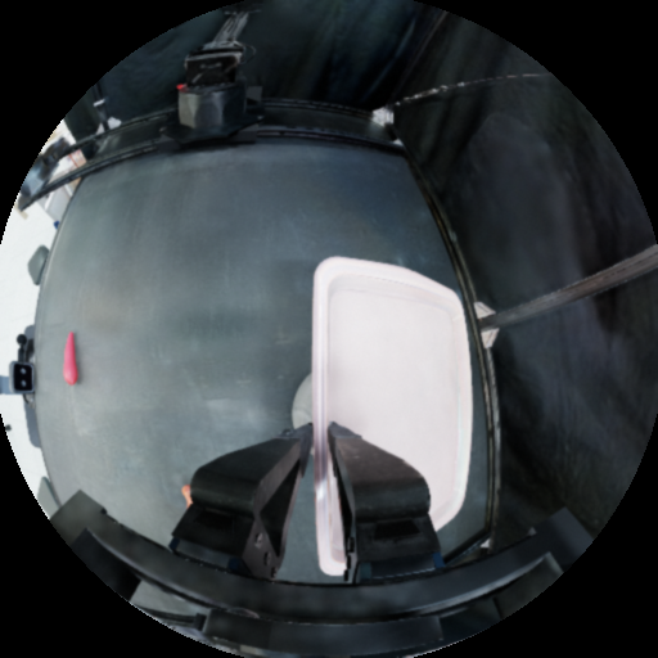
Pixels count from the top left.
Prompt: What's the range from the camera to the spot at pixel <323, 217>, in metres? Answer in a sentence.
Response: I'd say 0.317 meters.

Prompt: How far is the spot at pixel <323, 217> to the spot at pixel <153, 323>, in metres? Answer in a sentence.
Response: The distance is about 0.271 meters.

Prompt: How distant is the spot at pixel <316, 300> from the spot at pixel <174, 347>, in metres? Tell me briefly.
Response: About 0.200 meters.

Prompt: Which is the more faraway one, the spot at pixel <316, 300> or the spot at pixel <294, 355>? Tell me briefly.
Response: The spot at pixel <294, 355>.

Prompt: What is the Euclidean distance between the spot at pixel <463, 477> and the spot at pixel <261, 391>, in metres? Answer in a sentence.
Response: My estimate is 0.226 meters.

Prompt: From this vantage point, how far off is the spot at pixel <463, 477>, in metres? Answer in a sentence.
Response: It's 0.161 meters away.

Prompt: The spot at pixel <174, 347> closer than 0.16 meters to the lens? Answer yes or no.
Response: No.

Prompt: distance camera the spot at pixel <153, 323>
In metres, please. Tell me briefly.
Response: Somewhere near 0.225 meters.

